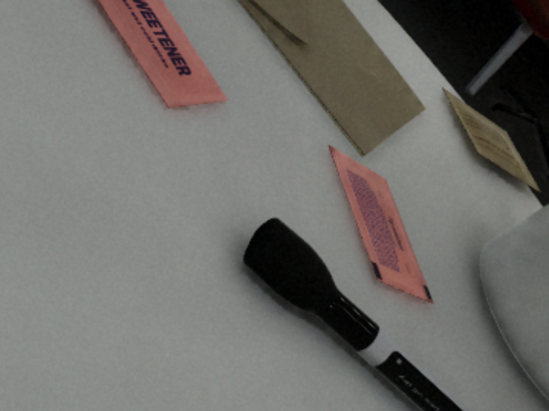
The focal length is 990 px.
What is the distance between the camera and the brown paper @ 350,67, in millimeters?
441 millimetres
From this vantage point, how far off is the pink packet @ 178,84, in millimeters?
314 millimetres
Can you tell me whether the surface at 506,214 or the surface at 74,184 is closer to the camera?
The surface at 74,184
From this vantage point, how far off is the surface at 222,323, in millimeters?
259 millimetres
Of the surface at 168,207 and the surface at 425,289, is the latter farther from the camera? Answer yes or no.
Yes
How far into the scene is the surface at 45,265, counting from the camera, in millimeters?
224 millimetres
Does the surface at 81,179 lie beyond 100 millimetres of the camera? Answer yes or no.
Yes
